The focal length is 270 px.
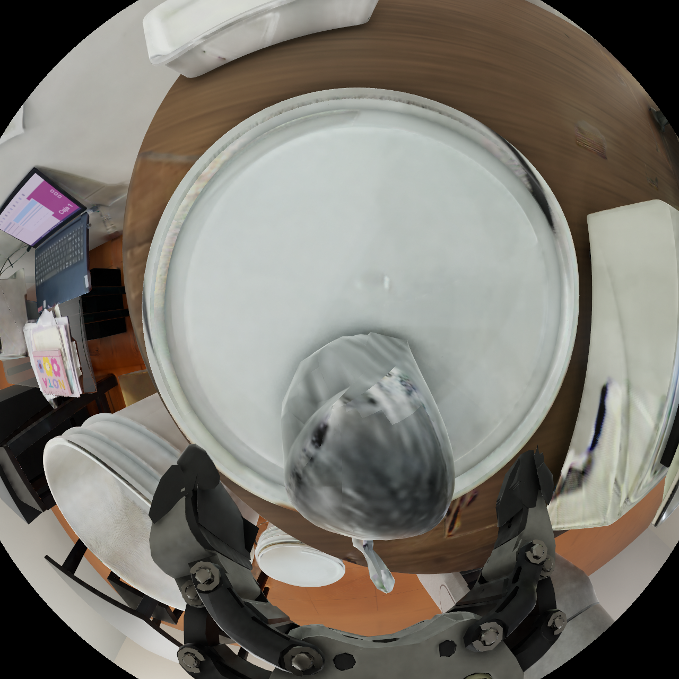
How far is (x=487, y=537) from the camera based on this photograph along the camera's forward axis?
0.665 feet

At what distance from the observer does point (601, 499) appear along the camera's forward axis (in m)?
0.115

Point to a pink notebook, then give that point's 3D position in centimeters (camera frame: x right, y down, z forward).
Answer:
(54, 372), at (-83.8, 9.6, 48.0)

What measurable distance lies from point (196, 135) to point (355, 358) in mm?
196

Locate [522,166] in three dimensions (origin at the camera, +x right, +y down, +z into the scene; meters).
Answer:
(0.125, -0.119, 0.129)

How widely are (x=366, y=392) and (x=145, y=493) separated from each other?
219 millimetres

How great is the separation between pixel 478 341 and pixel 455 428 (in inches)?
2.42

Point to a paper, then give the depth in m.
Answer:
[62, 320], 0.484 m

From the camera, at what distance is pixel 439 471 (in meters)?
0.092

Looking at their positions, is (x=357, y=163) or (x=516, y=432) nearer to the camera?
(x=357, y=163)

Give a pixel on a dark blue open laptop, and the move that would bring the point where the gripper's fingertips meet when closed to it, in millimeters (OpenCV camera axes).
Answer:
(62, 278), offset (-826, -225, 377)

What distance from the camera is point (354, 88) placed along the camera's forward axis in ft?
0.404

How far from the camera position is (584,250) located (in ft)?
0.507

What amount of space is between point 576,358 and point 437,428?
0.178 metres

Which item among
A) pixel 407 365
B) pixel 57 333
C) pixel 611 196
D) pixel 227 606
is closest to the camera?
pixel 227 606

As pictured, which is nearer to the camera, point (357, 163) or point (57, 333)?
point (357, 163)

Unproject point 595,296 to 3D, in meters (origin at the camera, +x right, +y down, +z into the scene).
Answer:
(0.199, -0.034, 0.143)

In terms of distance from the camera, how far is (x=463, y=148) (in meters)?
0.138

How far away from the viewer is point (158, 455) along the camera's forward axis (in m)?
0.216

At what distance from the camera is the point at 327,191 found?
0.474 ft
